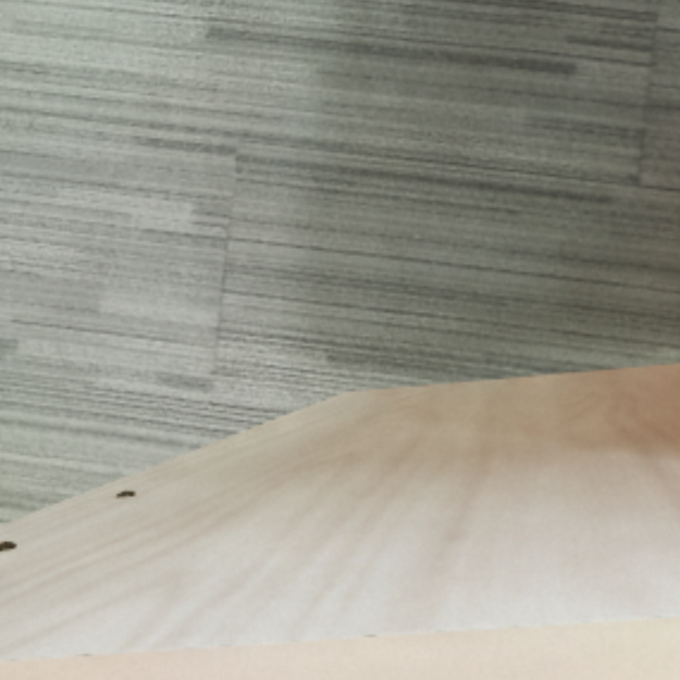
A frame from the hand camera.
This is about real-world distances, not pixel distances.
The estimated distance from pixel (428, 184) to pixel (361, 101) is 5.2 inches.
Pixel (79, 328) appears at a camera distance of 46.2 inches.
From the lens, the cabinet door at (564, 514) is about 11.5 inches away.
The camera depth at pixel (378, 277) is 42.5 inches.
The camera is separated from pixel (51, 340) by 46.5 inches.
